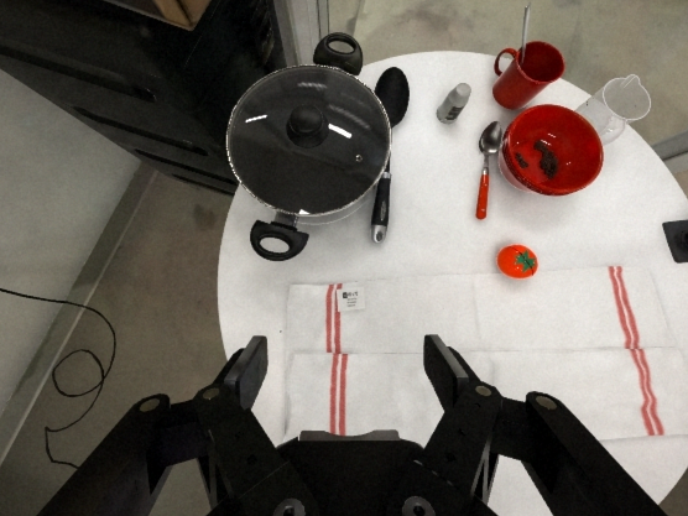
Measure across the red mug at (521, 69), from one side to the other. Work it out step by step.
Actual span ≈ 10.7 cm
Edge pixels: (504, 48), (540, 92)
Span in the image = sqrt((540 - 504)^2 + (92 - 48)^2) = 57 px
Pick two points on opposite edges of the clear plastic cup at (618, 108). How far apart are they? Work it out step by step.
Actual span ≈ 7.5 cm
Edge pixels: (601, 88), (629, 122)
Span in the image = sqrt((629 - 601)^2 + (122 - 88)^2) = 44 px
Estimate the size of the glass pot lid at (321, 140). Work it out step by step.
Actual span ≈ 24.4 cm
Edge pixels: (226, 140), (391, 140)
Span in the image = 391 - 226 = 165 px
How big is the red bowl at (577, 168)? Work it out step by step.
Actual span ≈ 15.8 cm
Edge pixels: (511, 126), (599, 170)
Span in the image = sqrt((599 - 511)^2 + (170 - 126)^2) = 98 px
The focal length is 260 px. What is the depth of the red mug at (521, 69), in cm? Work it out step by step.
Distance = focal length * actual span / span in the image = 260 * 10.7 / 57 = 48.8 cm
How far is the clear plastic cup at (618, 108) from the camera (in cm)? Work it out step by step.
Distance = focal length * actual span / span in the image = 260 * 7.5 / 44 = 44.3 cm
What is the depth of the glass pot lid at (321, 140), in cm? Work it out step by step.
Distance = focal length * actual span / span in the image = 260 * 24.4 / 165 = 38.4 cm
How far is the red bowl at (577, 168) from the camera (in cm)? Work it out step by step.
Distance = focal length * actual span / span in the image = 260 * 15.8 / 98 = 41.9 cm
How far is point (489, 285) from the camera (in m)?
0.457
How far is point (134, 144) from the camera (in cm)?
78.9
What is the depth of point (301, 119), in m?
0.335
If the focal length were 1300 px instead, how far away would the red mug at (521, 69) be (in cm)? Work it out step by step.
Distance = focal length * actual span / span in the image = 1300 * 10.7 / 57 = 244.0 cm
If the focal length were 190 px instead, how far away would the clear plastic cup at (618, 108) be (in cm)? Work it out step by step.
Distance = focal length * actual span / span in the image = 190 * 7.5 / 44 = 32.4 cm
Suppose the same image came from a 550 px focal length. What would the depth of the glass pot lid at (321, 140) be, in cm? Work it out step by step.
Distance = focal length * actual span / span in the image = 550 * 24.4 / 165 = 81.3 cm
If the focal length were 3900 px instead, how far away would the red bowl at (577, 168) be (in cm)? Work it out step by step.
Distance = focal length * actual span / span in the image = 3900 * 15.8 / 98 = 628.8 cm
